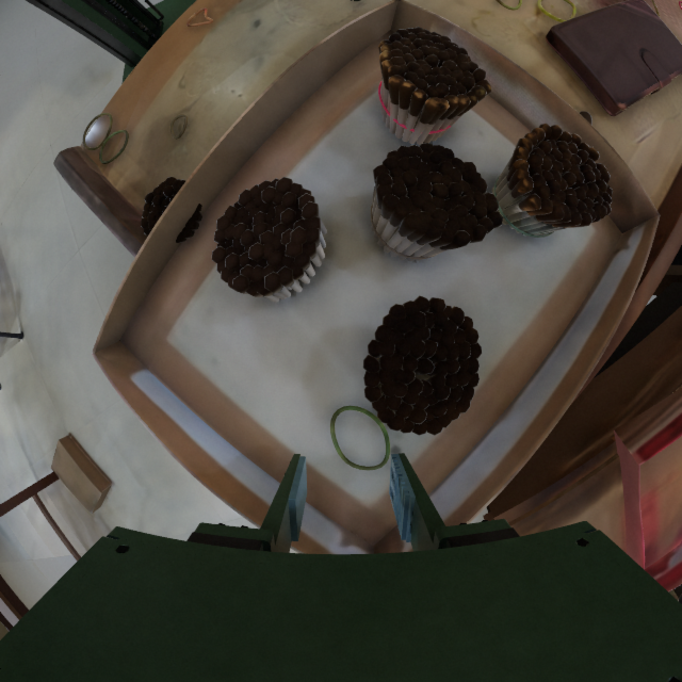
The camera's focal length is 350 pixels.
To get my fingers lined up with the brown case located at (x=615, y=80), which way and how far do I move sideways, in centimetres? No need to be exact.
22 cm right
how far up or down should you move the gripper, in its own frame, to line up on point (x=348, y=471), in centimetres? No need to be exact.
2 cm down
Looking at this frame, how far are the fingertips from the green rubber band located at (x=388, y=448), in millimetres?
45 mm
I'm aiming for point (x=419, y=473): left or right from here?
right
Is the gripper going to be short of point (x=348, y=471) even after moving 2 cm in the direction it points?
yep
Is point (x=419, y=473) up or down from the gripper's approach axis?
down
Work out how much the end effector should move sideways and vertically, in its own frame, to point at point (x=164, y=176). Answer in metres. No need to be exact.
0.15 m left, 0.20 m up
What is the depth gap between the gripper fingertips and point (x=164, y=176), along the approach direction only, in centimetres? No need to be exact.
9 cm
